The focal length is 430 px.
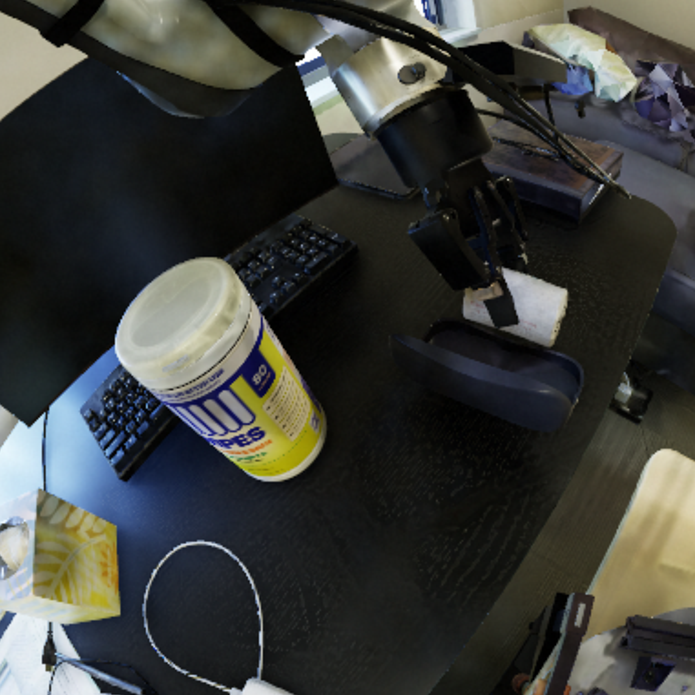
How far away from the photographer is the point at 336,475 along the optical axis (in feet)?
1.326

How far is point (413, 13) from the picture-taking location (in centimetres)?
23.4

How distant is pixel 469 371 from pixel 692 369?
1033 millimetres

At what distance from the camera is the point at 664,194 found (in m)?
0.964

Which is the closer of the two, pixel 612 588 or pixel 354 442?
pixel 612 588

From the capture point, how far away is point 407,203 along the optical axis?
2.157 ft

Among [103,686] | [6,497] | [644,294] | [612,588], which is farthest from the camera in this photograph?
[6,497]

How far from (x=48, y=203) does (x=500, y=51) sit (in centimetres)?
43.9

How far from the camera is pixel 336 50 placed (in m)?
0.252

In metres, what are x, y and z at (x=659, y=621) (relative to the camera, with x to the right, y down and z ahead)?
(0.214, 0.181, 0.192)

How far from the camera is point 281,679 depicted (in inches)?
11.50

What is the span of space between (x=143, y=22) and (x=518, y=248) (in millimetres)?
302

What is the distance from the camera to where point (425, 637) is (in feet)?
0.942

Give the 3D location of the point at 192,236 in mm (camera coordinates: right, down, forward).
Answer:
(-191, -141, 495)

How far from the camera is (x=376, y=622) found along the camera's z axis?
1.004 feet

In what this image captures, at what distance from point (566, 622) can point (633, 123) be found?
1.697 metres

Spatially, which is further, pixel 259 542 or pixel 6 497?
pixel 6 497
